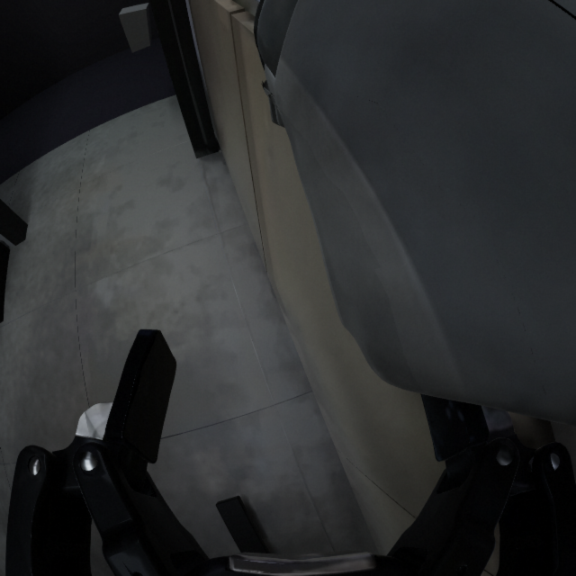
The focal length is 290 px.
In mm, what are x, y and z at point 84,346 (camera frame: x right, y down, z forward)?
(-710, 205, 839)

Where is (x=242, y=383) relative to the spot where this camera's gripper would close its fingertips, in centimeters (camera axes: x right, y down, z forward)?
(-13.4, 26.5, 70.9)

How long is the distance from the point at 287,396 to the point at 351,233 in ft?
2.542

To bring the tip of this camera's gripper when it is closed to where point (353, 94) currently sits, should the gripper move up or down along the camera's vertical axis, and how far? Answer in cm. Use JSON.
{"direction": "up", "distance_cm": 5.7}

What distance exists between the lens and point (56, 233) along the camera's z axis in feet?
3.363

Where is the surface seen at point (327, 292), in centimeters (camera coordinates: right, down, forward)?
(3.6, 0.4, 27.2)

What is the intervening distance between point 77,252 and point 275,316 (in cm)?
86.0

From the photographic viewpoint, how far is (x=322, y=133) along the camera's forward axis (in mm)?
83

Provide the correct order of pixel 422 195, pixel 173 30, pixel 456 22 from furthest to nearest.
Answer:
pixel 173 30, pixel 422 195, pixel 456 22

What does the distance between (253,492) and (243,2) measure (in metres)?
1.025

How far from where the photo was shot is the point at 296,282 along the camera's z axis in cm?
41.8

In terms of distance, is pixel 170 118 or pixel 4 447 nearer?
pixel 4 447

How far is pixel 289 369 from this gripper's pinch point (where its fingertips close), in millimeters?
759

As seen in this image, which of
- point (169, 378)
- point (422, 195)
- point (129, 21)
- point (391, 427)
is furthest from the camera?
point (129, 21)

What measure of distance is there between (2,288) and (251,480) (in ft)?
4.403

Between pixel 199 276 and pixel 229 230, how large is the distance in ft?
0.646

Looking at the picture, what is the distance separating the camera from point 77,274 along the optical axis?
94.6cm

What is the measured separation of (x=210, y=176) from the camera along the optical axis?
1106mm

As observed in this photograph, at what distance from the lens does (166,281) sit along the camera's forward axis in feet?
3.055

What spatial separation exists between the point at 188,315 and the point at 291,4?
35.26 inches

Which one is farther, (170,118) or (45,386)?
(170,118)

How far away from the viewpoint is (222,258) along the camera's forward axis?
3.153 feet

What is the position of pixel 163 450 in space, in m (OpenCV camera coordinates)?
(-0.369, 0.481, 0.725)

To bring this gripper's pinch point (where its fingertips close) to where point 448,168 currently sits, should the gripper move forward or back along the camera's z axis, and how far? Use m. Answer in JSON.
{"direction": "back", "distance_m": 0.057}

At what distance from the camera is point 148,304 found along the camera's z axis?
900 mm

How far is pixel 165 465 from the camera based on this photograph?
2.320ft

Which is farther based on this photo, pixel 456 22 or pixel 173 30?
pixel 173 30
